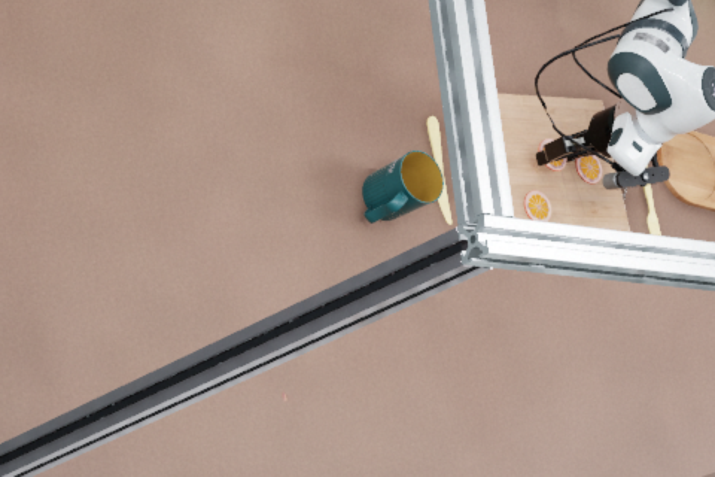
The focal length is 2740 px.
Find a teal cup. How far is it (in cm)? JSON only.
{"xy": [388, 190], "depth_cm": 403.7}
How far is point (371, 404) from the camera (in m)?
3.965
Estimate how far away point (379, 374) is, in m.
3.993
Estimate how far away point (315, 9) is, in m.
4.142
